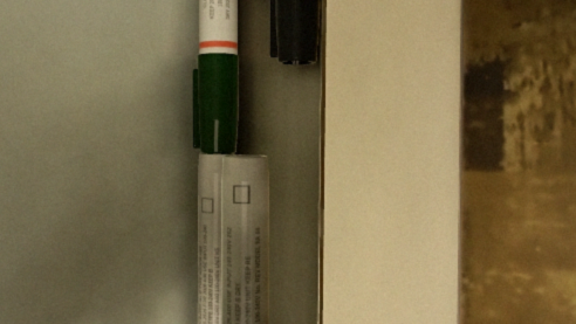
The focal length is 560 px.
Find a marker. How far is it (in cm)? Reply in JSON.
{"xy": [242, 235], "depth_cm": 18.6}
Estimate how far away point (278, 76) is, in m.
0.237
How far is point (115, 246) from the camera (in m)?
0.202
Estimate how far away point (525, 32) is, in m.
0.927
